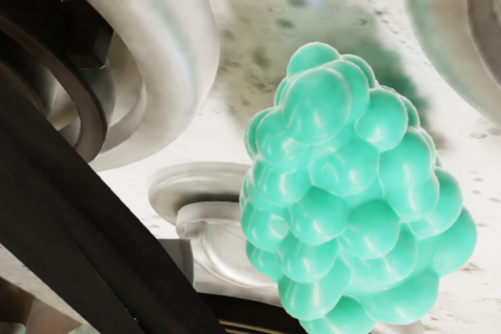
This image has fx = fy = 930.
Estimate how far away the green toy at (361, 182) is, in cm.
16.2
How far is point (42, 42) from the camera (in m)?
0.141
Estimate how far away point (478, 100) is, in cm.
14.0
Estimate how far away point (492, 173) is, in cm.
19.2
